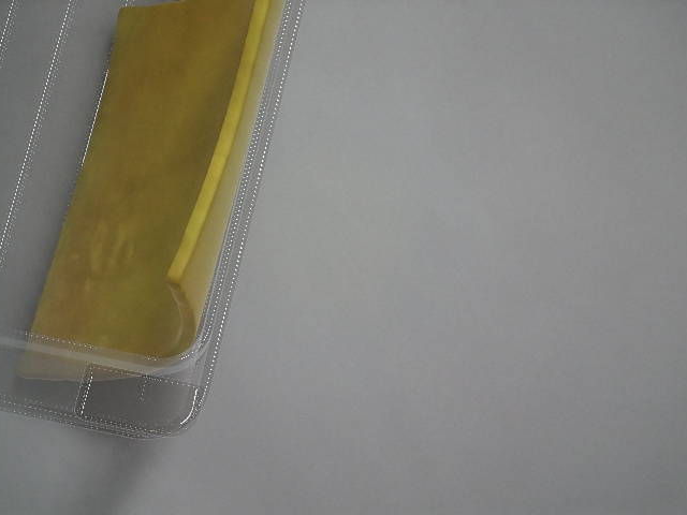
Distance, the spot at pixel [301, 194] to the spot at pixel [145, 484] in millimetres?
66

Distance, the spot at pixel [225, 101] to the spot at pixel [442, 344] in millimetres?
63

Distance, the spot at pixel [240, 281] to the spot at pixel [330, 346] in millimetres?
22

Can you tell how far the spot at pixel [240, 281] is from the camera in millimetres?
537

Find the distance between the spot at pixel [225, 101] and the camera. Answer in millimetres.
516

What depth does the camera see the spot at pixel [145, 484] at in millimetres?
521

the depth at the spot at pixel [301, 194] in millimetres?
545

What's the distance to the spot at pixel [442, 344] from the camera position in millimetres?
533

